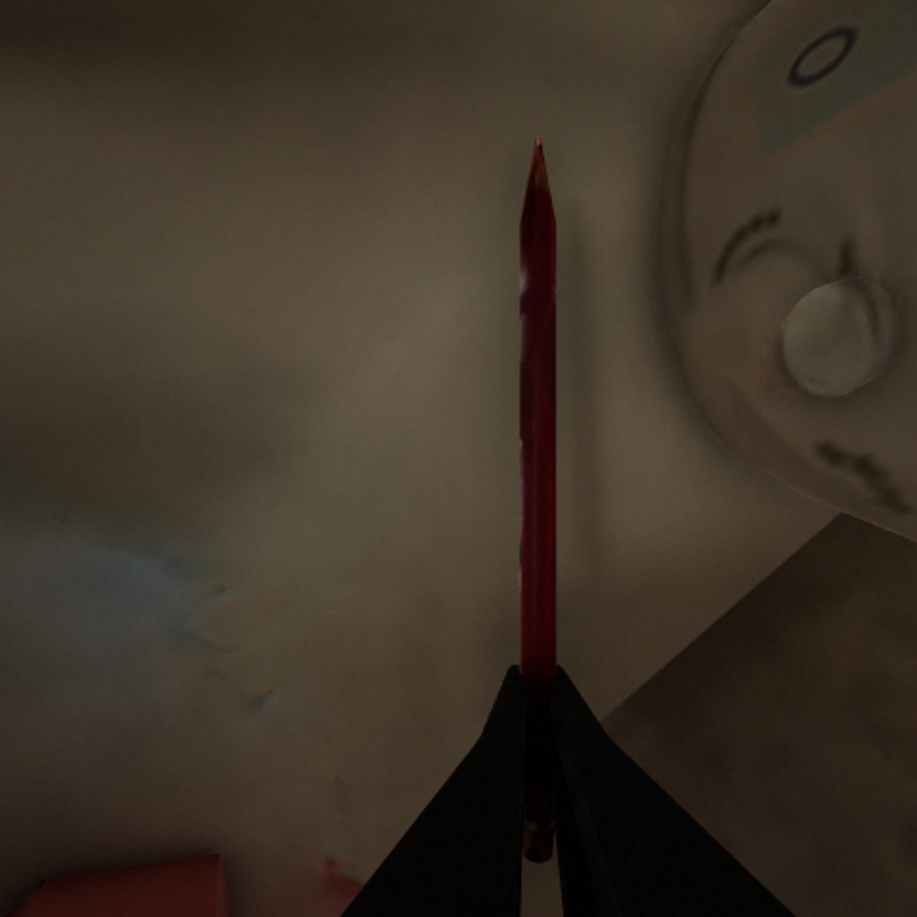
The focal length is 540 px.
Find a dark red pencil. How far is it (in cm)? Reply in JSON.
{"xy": [539, 344], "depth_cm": 11.8}
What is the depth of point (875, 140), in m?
0.101
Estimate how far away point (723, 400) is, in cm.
17.1
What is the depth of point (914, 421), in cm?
11.5
